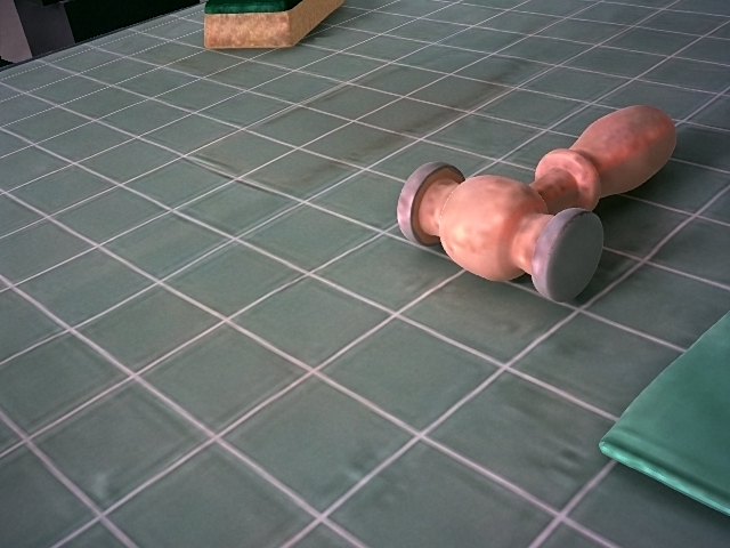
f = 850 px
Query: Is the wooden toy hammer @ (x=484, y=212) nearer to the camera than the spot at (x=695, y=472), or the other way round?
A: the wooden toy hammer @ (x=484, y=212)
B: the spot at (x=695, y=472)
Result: B
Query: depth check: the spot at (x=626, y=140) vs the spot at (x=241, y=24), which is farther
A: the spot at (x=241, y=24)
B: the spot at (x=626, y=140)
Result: A
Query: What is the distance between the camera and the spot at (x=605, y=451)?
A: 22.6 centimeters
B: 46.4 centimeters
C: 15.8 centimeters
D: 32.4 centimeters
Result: A
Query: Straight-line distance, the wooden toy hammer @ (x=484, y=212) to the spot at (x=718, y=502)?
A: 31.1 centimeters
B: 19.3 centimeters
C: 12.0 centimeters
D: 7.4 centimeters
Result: C
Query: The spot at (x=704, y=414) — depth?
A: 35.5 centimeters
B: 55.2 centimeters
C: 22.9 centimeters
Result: C
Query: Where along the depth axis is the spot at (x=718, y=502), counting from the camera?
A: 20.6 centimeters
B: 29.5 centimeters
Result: A
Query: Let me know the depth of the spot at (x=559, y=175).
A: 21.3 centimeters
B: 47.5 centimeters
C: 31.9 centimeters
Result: C
